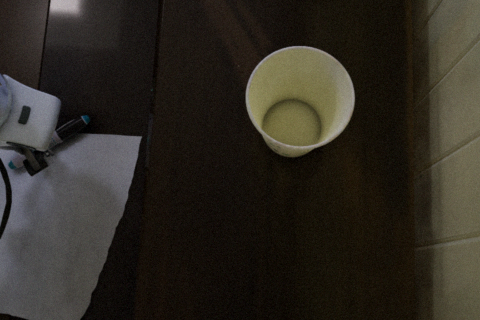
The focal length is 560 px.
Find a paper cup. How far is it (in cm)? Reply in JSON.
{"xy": [291, 96], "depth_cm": 57.0}
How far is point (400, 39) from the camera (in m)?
0.587
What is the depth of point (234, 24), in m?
0.601
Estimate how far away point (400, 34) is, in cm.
58.8
